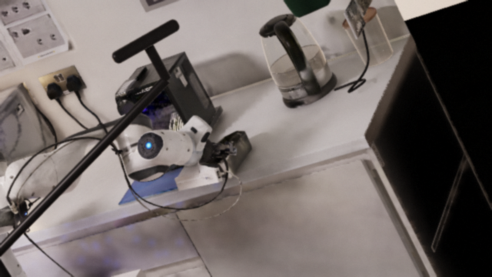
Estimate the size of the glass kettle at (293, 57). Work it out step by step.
Actual size ≈ 26.2 cm
Endpoints: (274, 17), (315, 101)
Size in pixels = √((315 − 274)² + (101 − 17)²) = 93 px
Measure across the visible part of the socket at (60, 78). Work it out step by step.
Actual size ≈ 8.4 cm
Endpoints: (58, 70), (66, 94)
Size in pixels = √((66 − 58)² + (94 − 70)²) = 25 px
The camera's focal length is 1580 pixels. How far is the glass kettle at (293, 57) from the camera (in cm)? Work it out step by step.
Depth = focal length × actual size / size in pixels = 1580 × 26.2 / 93 = 445.1 cm
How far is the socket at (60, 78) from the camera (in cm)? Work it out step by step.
Depth = focal length × actual size / size in pixels = 1580 × 8.4 / 25 = 530.9 cm
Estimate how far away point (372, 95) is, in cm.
427.0
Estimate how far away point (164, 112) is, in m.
4.458
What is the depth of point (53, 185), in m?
3.902
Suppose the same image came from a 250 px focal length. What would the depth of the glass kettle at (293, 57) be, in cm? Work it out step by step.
Depth = focal length × actual size / size in pixels = 250 × 26.2 / 93 = 70.4 cm
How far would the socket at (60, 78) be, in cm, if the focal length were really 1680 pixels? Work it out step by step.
Depth = focal length × actual size / size in pixels = 1680 × 8.4 / 25 = 564.5 cm
